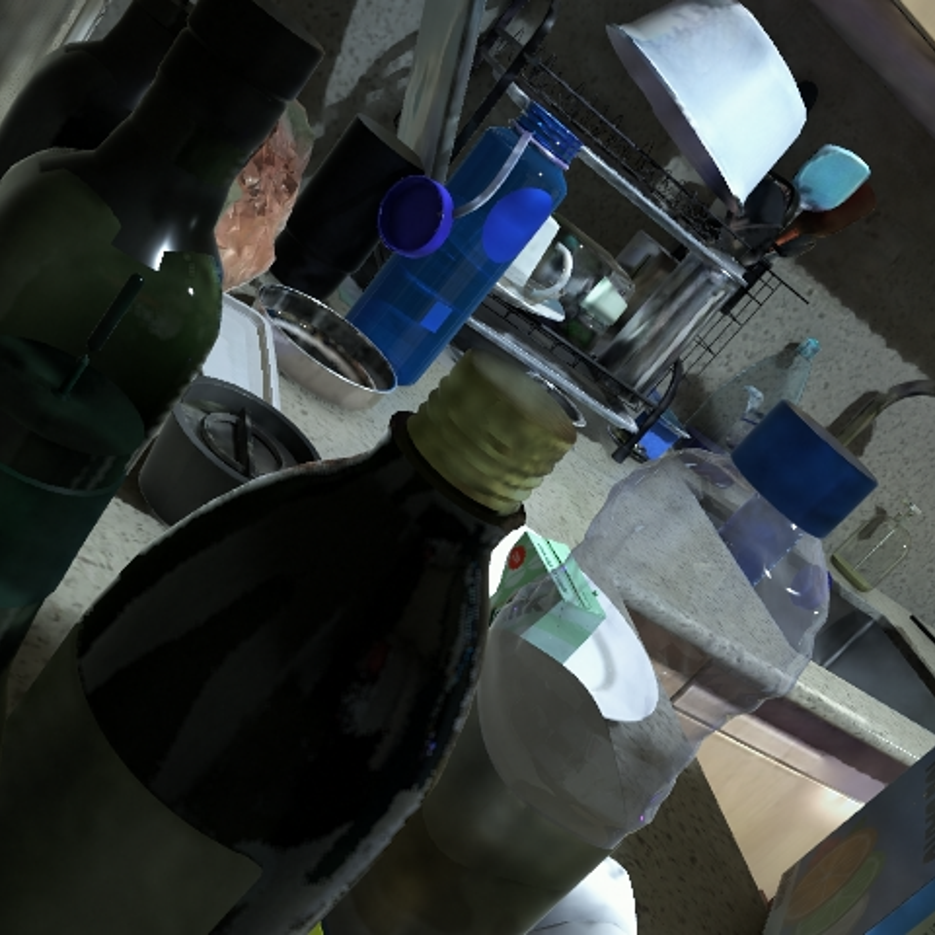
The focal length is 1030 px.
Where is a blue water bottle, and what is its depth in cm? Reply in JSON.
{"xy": [466, 258], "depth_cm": 91.7}
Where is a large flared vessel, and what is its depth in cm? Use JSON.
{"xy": [741, 78], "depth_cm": 112.4}
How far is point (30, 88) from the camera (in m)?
0.333
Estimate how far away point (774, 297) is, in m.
1.557
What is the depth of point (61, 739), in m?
0.229
